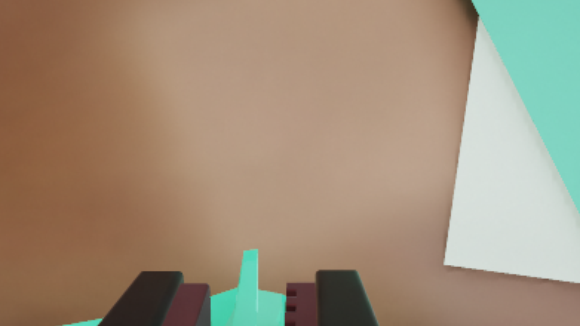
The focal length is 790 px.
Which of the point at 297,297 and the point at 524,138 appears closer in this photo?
the point at 297,297

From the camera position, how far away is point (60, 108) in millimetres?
158

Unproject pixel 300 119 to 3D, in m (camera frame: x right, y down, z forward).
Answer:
(0.002, -0.009, 0.161)

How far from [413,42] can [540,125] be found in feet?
0.101

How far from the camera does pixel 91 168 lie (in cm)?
15.8

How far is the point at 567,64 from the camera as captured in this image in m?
0.161

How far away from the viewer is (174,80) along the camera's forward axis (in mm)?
160

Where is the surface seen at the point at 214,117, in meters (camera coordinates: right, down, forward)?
(-0.015, -0.009, 0.160)

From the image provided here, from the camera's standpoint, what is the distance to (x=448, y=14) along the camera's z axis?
0.164 meters

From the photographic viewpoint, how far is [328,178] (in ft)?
0.530

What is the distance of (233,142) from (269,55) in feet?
0.062

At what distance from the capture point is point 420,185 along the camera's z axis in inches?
6.41

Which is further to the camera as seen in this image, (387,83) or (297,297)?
(387,83)

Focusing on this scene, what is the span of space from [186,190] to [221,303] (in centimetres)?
3.9

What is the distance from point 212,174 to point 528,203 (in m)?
0.065

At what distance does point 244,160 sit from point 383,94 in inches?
1.24

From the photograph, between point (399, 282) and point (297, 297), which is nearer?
point (297, 297)

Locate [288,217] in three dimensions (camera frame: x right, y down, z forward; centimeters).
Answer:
(0.0, 1.1, 16.1)

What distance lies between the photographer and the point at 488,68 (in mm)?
162

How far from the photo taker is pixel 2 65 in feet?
0.516

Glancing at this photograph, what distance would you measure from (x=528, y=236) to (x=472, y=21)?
0.046m
